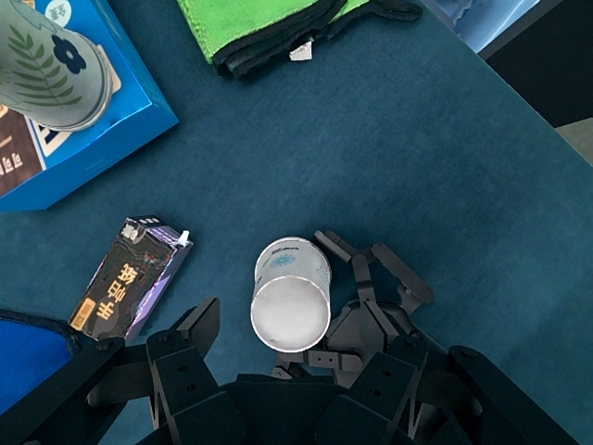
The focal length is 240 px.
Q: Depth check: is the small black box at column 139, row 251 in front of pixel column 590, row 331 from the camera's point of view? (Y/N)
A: Y.
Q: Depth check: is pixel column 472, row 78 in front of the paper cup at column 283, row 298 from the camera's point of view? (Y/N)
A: N.
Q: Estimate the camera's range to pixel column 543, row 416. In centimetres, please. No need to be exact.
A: About 6 cm.
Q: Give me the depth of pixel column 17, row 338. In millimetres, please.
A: It's about 237 mm away.
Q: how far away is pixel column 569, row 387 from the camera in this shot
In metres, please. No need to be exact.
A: I'd estimate 0.25 m.
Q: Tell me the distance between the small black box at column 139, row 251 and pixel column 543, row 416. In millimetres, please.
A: About 244 mm apart.
